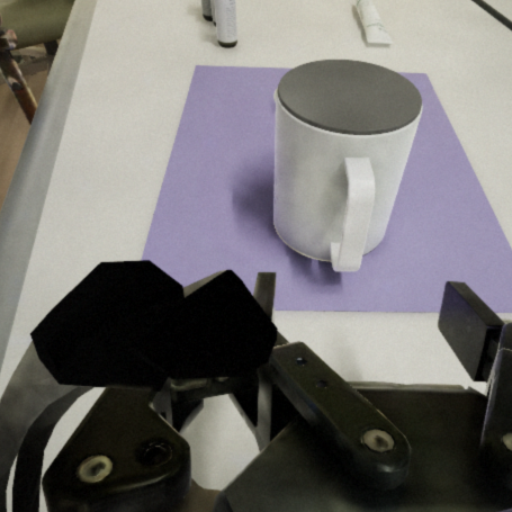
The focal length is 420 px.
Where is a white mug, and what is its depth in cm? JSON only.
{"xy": [356, 181], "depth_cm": 21.2}
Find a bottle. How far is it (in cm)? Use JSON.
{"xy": [226, 19], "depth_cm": 47.6}
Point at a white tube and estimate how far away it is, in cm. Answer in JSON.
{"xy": [374, 20], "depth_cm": 54.0}
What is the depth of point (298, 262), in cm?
28.5
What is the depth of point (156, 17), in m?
0.553
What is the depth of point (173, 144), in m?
0.365
